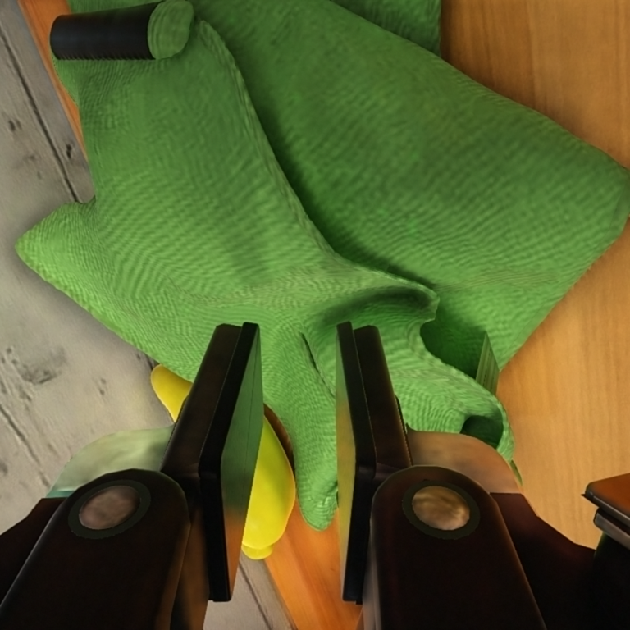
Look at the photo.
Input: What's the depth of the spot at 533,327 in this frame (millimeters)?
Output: approximately 136 mm
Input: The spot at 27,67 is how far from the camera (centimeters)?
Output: approximately 15.8 cm
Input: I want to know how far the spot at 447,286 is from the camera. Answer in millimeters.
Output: approximately 126 mm
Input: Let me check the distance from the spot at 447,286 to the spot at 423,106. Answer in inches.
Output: approximately 1.8 in
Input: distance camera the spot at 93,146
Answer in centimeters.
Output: approximately 11.4 cm
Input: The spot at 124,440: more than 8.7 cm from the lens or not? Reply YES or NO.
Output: NO
